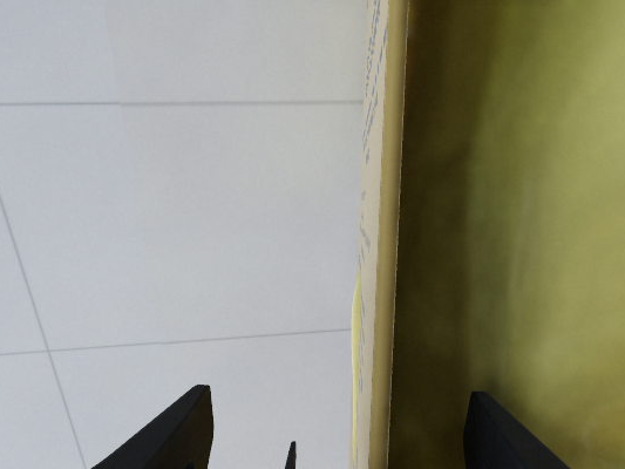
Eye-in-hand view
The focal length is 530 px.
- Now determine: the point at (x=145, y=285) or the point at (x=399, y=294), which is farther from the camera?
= point at (x=145, y=285)
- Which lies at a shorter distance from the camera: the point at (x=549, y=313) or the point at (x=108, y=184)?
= point at (x=549, y=313)
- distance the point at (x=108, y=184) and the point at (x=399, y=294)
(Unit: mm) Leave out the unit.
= 530
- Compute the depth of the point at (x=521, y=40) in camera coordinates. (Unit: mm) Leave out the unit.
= 132
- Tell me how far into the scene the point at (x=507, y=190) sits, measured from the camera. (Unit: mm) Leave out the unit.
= 115
